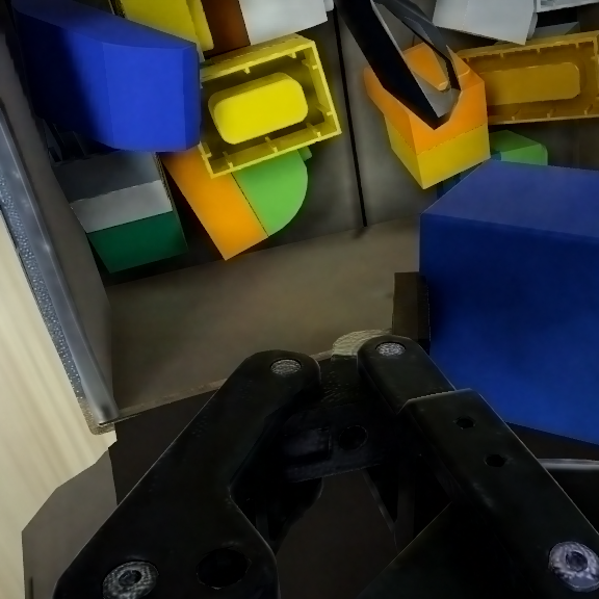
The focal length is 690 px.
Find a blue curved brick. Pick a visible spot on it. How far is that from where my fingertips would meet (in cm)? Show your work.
Where the fingertips would meet: pixel (530, 303), depth ≈ 17.3 cm
Blue curved brick: pixel (160, 105), depth ≈ 20.1 cm
Ahead = object depth − fingertip depth = 20.1 − 17.3 = 2.8 cm
Right of the fingertips ≈ -10.3 cm
Down from the fingertips ≈ -5.8 cm
Distance = √(ahead² + right² + down²) = √(2.8² + (-10.3)² + (-5.8)²) = 12.1 cm
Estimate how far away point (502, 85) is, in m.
0.292
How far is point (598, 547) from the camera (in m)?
0.076
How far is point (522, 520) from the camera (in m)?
0.079
